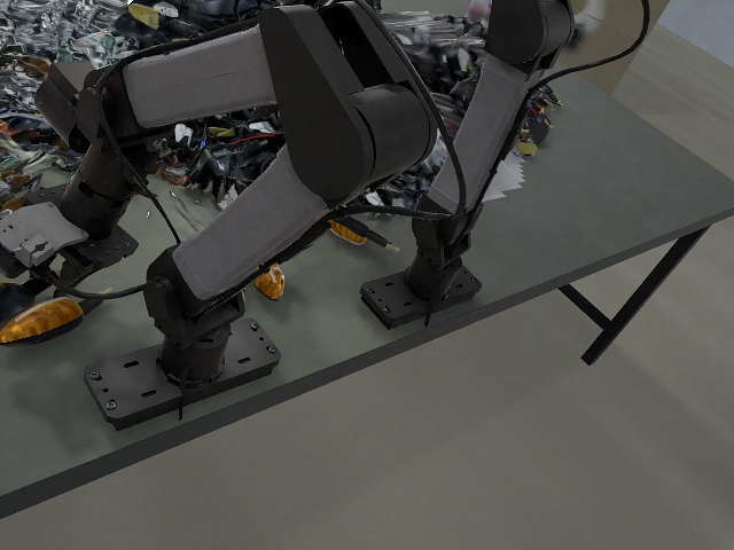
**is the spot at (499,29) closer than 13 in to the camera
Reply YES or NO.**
NO

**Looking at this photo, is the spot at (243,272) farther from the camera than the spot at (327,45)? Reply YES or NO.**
YES

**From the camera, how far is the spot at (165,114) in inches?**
20.5 in

